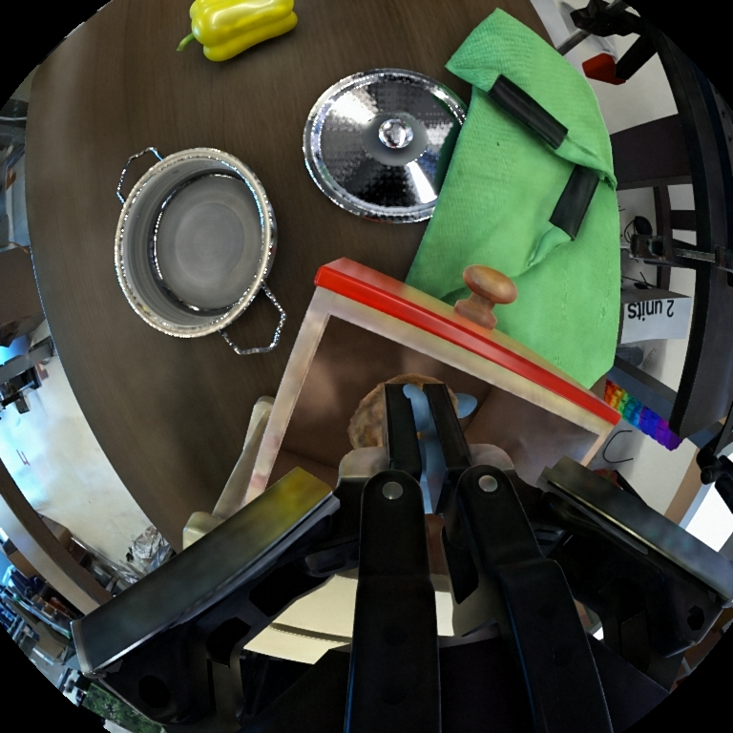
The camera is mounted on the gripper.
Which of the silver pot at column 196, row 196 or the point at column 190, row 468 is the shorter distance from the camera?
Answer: Going with the silver pot at column 196, row 196.
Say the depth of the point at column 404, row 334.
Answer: 74 mm, roughly.
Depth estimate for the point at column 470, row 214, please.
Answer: It's 142 mm away.
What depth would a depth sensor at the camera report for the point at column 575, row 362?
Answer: Estimated at 180 mm.
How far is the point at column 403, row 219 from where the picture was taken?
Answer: About 149 mm from the camera.
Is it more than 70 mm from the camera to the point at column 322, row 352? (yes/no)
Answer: Yes
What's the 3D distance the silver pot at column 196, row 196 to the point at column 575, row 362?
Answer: Somewhere around 266 mm.
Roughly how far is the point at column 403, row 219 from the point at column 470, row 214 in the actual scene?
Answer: 36 mm or so.
